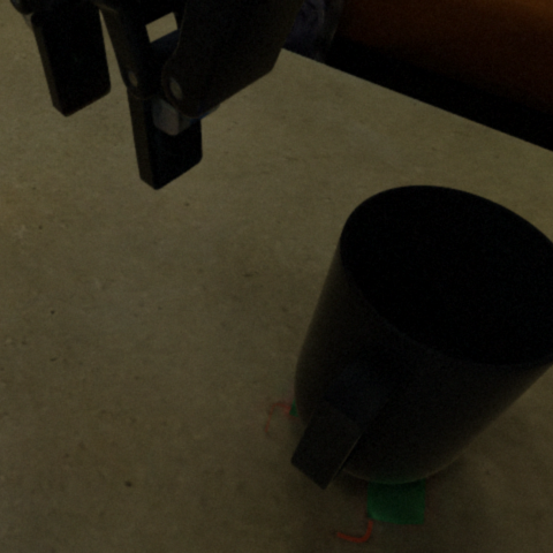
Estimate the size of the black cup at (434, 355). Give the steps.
Actual span: about 11.7 cm
Edges: (389, 483), (489, 200)
Span in the image = sqrt((489 - 389)^2 + (483 - 200)^2) = 300 px
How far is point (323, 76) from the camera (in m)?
0.477
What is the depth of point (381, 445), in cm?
22.6
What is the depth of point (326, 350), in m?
0.223
